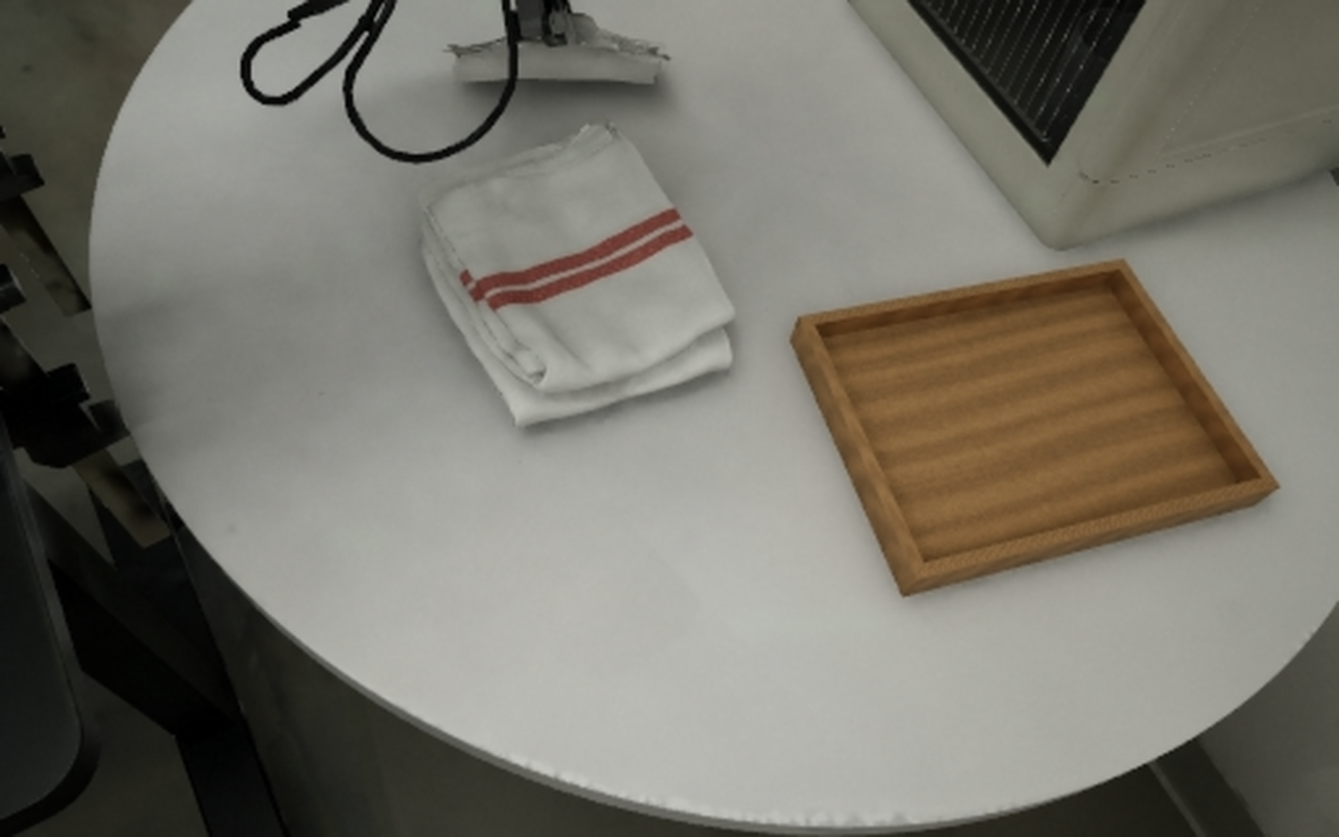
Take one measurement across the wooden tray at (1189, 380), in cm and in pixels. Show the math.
Actual span ≈ 15.9 cm
Edges: (1117, 272), (1255, 478)
Span in pixels = sqrt((1255 - 1117)^2 + (478 - 272)^2) = 248 px
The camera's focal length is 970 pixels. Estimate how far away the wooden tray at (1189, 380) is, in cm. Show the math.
Distance from the camera = focal length * actual span / span in pixels = 970 * 15.9 / 248 = 62.2 cm
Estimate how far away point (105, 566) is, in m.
0.829
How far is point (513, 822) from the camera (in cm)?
113.9
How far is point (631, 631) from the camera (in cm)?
50.7
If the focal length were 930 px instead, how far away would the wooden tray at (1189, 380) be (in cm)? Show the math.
Distance from the camera = focal length * actual span / span in pixels = 930 * 15.9 / 248 = 59.6 cm
